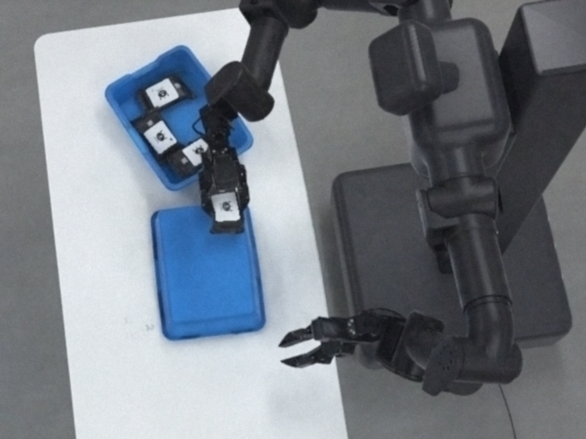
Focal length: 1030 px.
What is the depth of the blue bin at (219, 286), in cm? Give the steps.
Real size: about 24.2 cm
Edges: (155, 276), (258, 265)
Apparent size = sqrt((258 - 155)^2 + (276 - 265)^2) = 104 px
Distance from the camera = focal length * real size / apparent size = 1030 * 24.2 / 104 = 239.7 cm
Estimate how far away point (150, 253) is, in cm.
242.2
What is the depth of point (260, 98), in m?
2.09
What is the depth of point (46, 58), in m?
2.58
